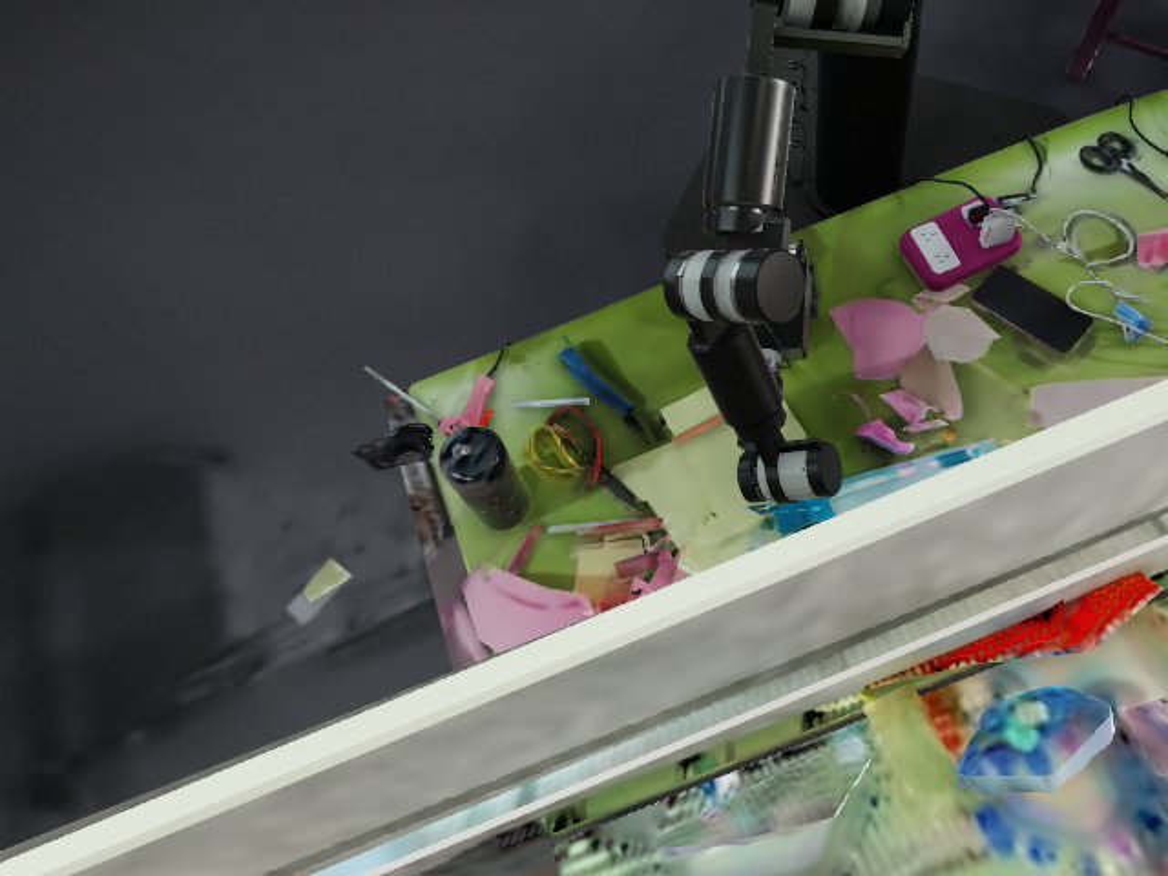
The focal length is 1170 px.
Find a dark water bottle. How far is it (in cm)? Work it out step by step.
Location: (491, 497)
Edges: (461, 498), (510, 458)
Apparent size = √((510 - 461)² + (498 - 458)²) = 63 px
Actual size ≈ 7.8 cm
Depth = focal length · actual size / apparent size = 1170 · 7.8 / 63 = 144.9 cm
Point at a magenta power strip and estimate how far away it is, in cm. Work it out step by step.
Location: (940, 269)
Edges: (944, 211), (975, 275)
Apparent size = √((975 - 944)² + (275 - 211)²) = 71 px
Actual size ≈ 10.3 cm
Depth = focal length · actual size / apparent size = 1170 · 10.3 / 71 = 169.7 cm
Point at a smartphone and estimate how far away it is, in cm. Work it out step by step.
Location: (1010, 291)
Edges: (983, 281), (1081, 341)
Apparent size = √((1081 - 983)² + (341 - 281)²) = 115 px
Actual size ≈ 14.9 cm
Depth = focal length · actual size / apparent size = 1170 · 14.9 / 115 = 151.6 cm
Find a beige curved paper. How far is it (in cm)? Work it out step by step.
Location: (966, 327)
Edges: (925, 404), (970, 310)
Apparent size = √((970 - 925)² + (404 - 310)²) = 104 px
Actual size ≈ 13.5 cm
Depth = focal length · actual size / apparent size = 1170 · 13.5 / 104 = 151.9 cm
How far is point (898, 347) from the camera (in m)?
1.57
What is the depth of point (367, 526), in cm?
247.5
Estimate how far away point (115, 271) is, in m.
2.89
